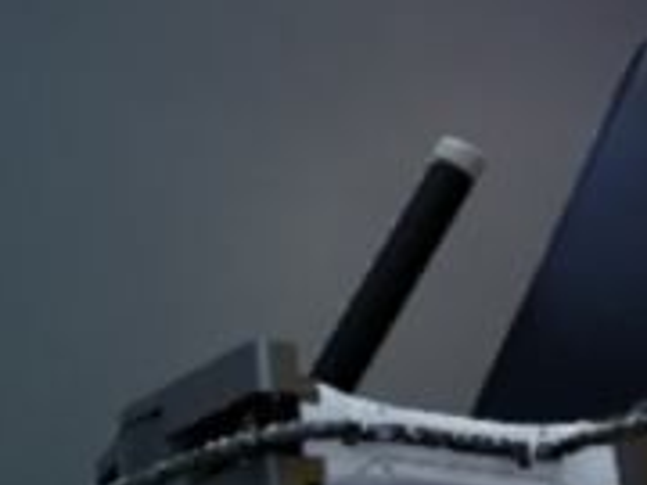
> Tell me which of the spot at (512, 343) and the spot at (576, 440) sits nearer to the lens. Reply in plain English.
The spot at (576, 440) is nearer the lens.
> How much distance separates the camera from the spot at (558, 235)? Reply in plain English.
The camera is 1.44 m from the spot at (558, 235).
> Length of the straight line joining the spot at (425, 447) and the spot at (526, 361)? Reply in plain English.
Straight line: 0.40 m.
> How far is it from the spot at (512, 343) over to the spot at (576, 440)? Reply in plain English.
My estimate is 0.38 m.
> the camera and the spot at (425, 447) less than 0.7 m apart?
nope
